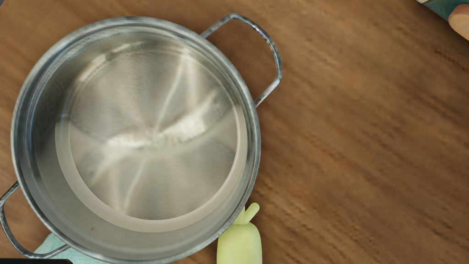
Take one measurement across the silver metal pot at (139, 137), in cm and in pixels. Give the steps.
Real size ≈ 10.0 cm
Edge pixels: (11, 127), (260, 144)
Apparent size = √((260 − 11)² + (144 − 127)²) = 250 px
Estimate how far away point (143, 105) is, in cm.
17.5
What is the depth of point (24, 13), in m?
0.175
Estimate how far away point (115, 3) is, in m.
0.173
